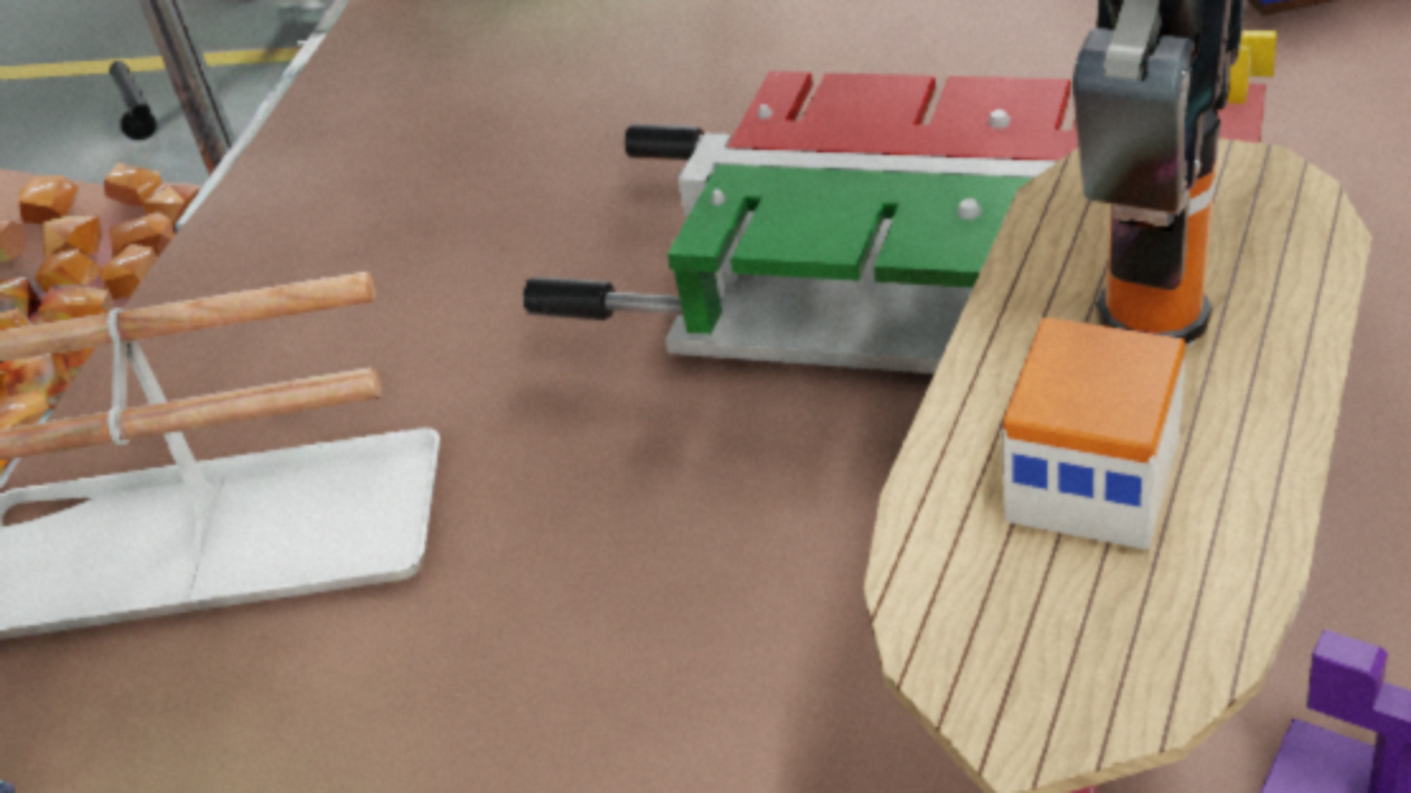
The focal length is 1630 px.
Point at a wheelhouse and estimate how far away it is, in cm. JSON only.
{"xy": [1069, 451], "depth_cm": 44.3}
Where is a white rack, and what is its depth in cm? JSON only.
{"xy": [293, 540], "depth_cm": 82.4}
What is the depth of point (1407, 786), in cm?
59.9
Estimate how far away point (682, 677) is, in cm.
72.6
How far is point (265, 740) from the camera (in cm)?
72.5
